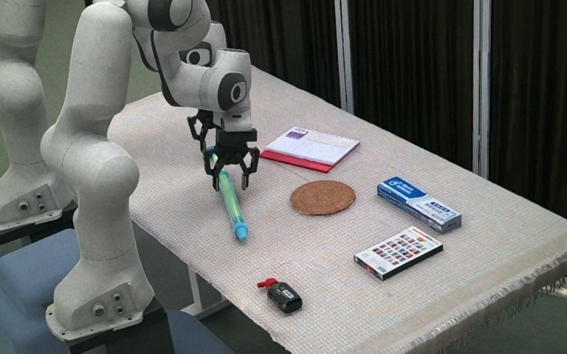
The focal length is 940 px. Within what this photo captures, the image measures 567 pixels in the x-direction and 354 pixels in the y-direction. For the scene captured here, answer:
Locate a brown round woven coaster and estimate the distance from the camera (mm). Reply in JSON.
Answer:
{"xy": [311, 194], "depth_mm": 2280}

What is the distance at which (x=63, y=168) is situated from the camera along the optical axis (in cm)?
175.9

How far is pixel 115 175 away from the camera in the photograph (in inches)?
66.68

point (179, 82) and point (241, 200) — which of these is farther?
point (241, 200)

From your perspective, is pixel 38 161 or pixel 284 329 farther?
pixel 38 161

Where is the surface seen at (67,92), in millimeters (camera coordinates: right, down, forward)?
(-398, -156, 1735)

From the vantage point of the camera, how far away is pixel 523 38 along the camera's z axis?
263.3cm

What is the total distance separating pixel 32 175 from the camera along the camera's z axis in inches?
88.18

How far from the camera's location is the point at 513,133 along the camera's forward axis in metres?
2.79

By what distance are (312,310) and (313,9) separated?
4.683 ft

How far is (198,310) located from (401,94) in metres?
0.96

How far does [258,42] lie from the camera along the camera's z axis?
3.19 meters

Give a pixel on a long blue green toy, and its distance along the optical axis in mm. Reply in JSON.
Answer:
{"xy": [232, 207], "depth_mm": 2218}

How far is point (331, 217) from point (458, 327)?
1.519 feet

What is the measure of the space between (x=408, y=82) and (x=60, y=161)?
1.49 m

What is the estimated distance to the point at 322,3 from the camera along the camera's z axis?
9.995ft

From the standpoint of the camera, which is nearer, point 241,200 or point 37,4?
point 37,4

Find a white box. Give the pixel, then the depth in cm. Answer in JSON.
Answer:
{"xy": [398, 257], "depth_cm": 200.0}

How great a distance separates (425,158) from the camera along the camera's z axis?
7.851 ft

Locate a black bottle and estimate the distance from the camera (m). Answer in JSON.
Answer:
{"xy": [281, 290], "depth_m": 1.919}

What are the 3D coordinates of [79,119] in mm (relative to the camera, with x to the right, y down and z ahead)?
(-380, -108, 1752)
